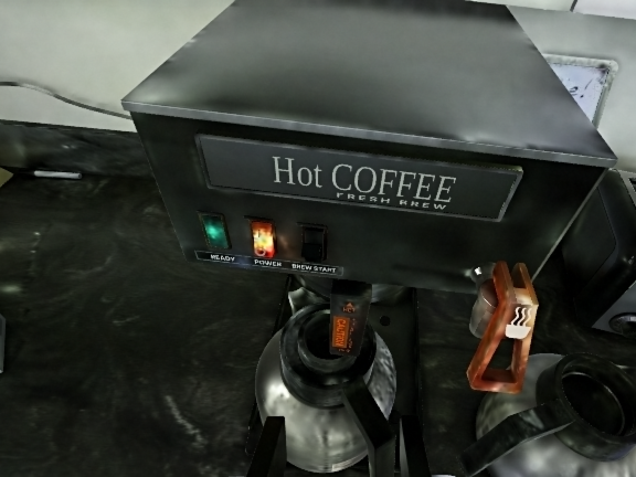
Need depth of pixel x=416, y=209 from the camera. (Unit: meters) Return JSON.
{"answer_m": 0.182}
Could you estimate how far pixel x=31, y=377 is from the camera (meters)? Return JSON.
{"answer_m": 0.545}
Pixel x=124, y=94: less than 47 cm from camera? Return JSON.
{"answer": false}
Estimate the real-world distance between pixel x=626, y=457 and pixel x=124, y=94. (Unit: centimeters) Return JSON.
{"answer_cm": 92.0}
